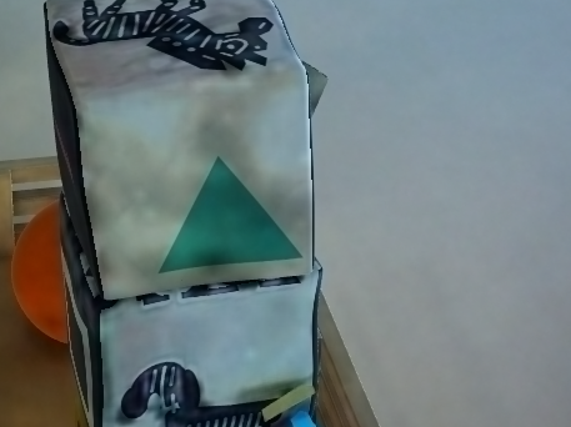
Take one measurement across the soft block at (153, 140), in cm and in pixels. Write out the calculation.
Physical size ≈ 8.6 cm
Opposite edges: (57, 152), (310, 121)
Size in pixels = √((310 - 57)² + (152 - 121)²) = 255 px
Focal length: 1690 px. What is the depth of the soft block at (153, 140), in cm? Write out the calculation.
Depth = focal length × physical size / size in pixels = 1690 × 8.6 / 255 = 57.0 cm
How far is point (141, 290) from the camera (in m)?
0.577
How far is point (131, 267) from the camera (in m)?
0.569
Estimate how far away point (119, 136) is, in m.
0.540
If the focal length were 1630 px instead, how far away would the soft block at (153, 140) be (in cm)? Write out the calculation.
Depth = focal length × physical size / size in pixels = 1630 × 8.6 / 255 = 55.0 cm
